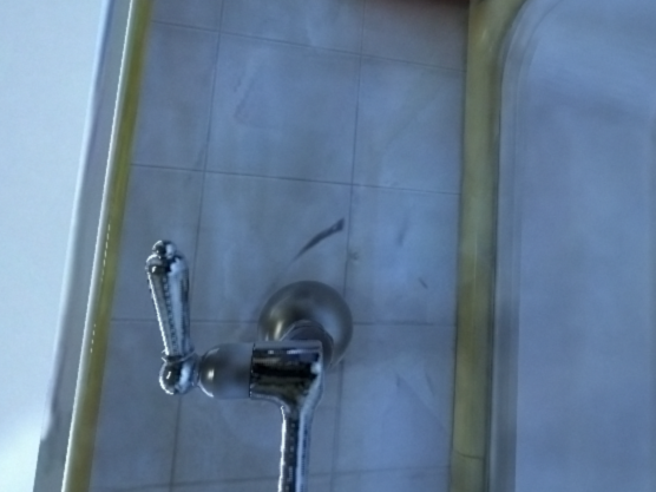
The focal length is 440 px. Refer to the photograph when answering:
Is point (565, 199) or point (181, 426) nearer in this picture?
point (565, 199)

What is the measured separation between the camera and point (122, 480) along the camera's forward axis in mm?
343

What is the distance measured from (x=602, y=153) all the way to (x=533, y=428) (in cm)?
21.7

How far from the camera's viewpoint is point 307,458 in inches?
9.93

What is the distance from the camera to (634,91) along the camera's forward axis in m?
0.289

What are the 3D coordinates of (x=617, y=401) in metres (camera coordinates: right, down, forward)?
(0.218, 0.113, 0.303)

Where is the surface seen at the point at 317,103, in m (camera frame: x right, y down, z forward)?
(-0.001, -0.117, 0.347)

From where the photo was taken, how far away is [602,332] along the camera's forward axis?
306mm

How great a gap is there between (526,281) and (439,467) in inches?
6.38

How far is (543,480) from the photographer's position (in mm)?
321

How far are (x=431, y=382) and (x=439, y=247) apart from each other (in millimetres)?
108

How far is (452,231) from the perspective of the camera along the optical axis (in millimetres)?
355

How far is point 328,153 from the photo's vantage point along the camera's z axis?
348 millimetres

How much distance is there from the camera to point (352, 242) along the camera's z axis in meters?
0.350

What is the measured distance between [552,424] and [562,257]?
12.4 cm

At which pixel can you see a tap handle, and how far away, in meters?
[177,379], 0.242 meters
